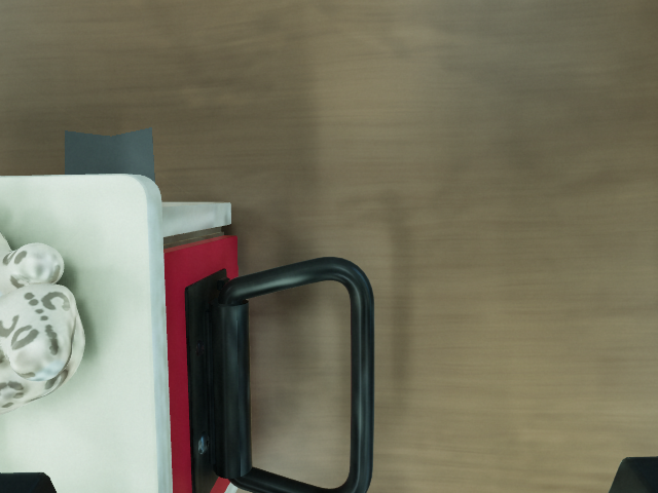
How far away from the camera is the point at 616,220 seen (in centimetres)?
23.3

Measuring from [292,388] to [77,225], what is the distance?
13.7 centimetres

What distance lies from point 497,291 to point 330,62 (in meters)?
0.125

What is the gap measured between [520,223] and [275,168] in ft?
0.364

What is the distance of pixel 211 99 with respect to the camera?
9.83 inches

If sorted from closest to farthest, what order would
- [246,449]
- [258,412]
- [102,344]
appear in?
[102,344]
[246,449]
[258,412]

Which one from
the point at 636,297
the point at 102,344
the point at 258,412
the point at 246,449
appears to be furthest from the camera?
the point at 258,412

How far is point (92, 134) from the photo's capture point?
258 millimetres

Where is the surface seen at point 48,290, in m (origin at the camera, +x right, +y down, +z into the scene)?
(-0.072, 0.011, 0.141)

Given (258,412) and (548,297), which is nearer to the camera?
(548,297)

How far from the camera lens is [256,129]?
0.248 metres

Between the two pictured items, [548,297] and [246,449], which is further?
[548,297]

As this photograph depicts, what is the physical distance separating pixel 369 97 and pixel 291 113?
0.035m

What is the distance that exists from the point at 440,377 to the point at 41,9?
0.250m

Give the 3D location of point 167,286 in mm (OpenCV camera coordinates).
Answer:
(-52, 13, 176)

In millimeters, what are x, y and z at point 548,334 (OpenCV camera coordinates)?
(96, 39, 241)

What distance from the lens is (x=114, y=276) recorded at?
0.513ft

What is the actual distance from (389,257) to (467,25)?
105mm

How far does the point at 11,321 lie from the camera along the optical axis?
133mm

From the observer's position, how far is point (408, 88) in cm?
23.8

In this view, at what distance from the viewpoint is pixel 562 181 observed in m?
0.234

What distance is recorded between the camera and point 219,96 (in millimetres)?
249
